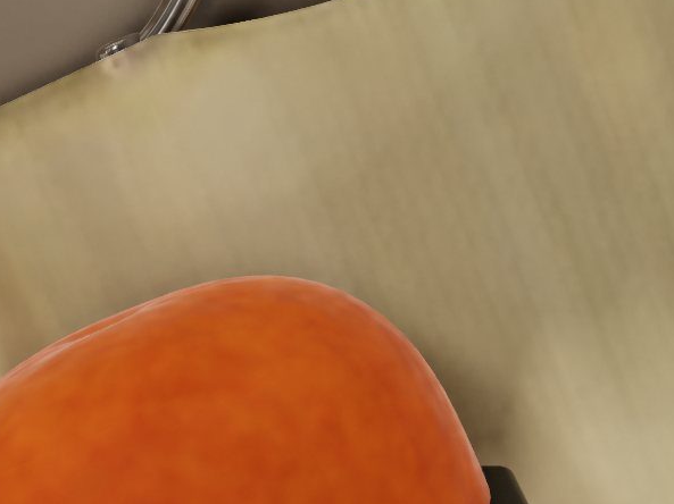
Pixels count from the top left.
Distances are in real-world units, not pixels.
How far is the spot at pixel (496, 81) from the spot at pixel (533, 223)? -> About 22 millimetres, straight-line.
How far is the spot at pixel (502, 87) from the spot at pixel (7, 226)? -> About 79 millimetres, straight-line.
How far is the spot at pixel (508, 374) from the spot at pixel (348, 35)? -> About 56 millimetres, straight-line.
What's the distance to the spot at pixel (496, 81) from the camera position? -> 201 millimetres or so.
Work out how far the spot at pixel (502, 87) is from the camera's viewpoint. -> Around 201 millimetres.
